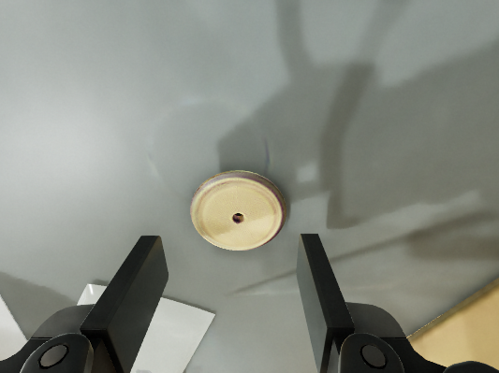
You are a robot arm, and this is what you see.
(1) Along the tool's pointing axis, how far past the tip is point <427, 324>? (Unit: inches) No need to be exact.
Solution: 1 in
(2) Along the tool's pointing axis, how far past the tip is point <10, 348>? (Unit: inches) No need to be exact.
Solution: 1 in
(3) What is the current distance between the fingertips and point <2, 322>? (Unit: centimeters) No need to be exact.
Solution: 16 cm
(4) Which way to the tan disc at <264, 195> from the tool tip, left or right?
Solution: Right
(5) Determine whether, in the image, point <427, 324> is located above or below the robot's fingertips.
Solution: Below
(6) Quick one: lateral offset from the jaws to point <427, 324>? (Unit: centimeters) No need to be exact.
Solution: 12 cm to the right
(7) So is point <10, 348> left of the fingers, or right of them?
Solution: Left
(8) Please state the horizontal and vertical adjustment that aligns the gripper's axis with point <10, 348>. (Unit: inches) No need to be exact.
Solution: 6 in to the left, 4 in down
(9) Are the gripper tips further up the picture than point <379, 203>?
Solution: No
